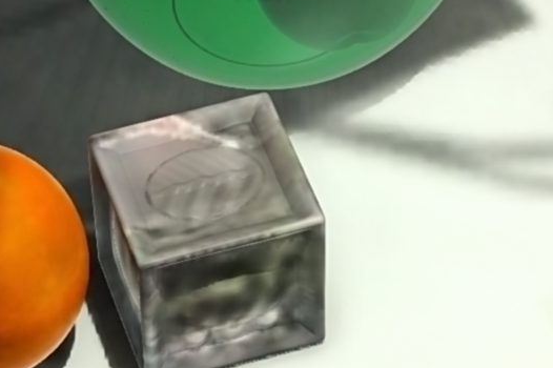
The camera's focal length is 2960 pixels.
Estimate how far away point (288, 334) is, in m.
0.857
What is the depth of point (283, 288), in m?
0.843
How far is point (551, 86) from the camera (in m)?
0.932
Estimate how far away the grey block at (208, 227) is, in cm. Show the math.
Real size ≈ 7.4 cm
Endpoints: (178, 113), (244, 361)
Size in the image = √((244 - 178)² + (361 - 113)²) = 257 px
Depth = focal length × real size / size in the image = 2960 × 7.4 / 257 = 85.2 cm
